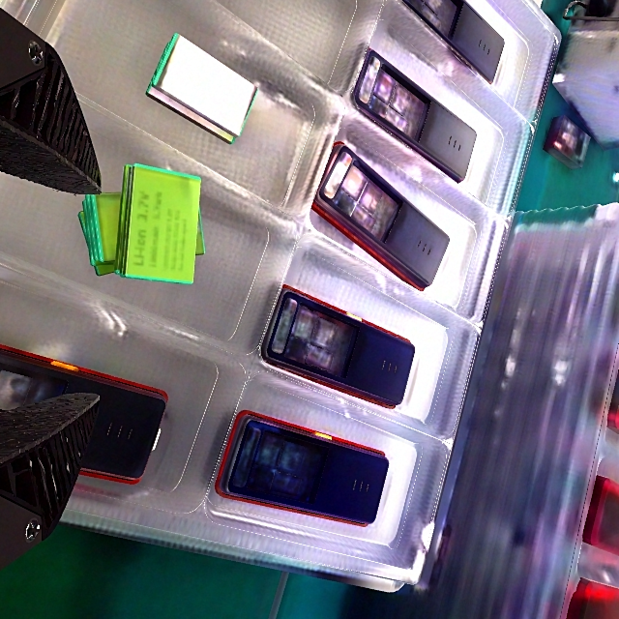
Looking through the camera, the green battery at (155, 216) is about two hundred seventy-five millimetres away.
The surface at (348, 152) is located two hundred twenty-seven millimetres from the end effector's fingertips.
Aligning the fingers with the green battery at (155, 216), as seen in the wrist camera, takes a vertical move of thirty-nine millimetres up.
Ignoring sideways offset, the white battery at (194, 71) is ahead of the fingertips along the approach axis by one hundred twenty-six millimetres.
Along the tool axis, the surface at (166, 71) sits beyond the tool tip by one hundred seventeen millimetres.
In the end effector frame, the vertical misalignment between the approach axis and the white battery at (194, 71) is one hundred twenty-nine millimetres up.
